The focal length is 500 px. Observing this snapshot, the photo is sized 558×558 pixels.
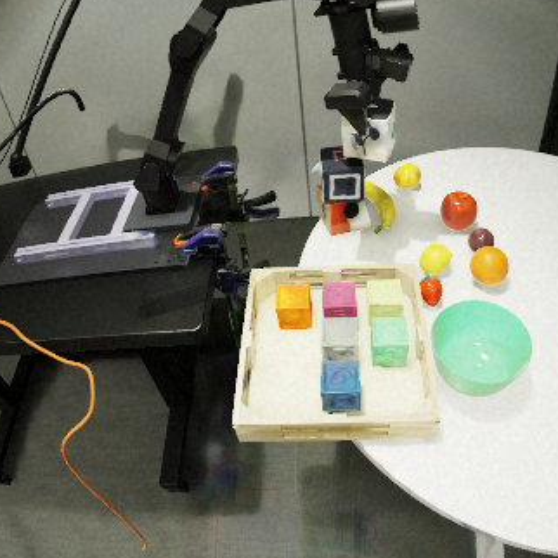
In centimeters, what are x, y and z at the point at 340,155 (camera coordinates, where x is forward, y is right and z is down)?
(90.3, 10.9, -22.9)

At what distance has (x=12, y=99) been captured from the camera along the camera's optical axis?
1801mm

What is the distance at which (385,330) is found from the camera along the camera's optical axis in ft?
2.409

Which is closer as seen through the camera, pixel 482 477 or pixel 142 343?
pixel 482 477

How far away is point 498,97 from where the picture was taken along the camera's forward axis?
1.762 m

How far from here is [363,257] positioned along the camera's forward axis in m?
0.936

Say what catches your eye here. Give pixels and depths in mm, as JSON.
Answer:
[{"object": "patterned cube", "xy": [343, 182], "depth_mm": 896}, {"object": "green bowl", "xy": [494, 356], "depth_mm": 728}, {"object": "green block", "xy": [397, 347], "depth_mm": 717}, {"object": "grey block", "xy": [333, 331], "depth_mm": 742}]

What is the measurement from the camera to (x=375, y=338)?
0.724 meters

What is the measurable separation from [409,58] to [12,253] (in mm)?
896

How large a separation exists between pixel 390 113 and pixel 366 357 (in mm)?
391

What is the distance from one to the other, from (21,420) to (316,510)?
3.698 ft

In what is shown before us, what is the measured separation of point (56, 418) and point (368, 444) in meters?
1.369

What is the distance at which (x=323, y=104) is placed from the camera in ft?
6.068

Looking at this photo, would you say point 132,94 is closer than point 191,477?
No

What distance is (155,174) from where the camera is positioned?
92.0 cm

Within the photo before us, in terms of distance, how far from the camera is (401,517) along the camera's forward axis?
49.79 inches

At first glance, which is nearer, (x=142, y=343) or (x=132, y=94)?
(x=142, y=343)

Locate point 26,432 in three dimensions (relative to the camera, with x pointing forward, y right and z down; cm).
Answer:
(160.9, -92.7, 52.0)
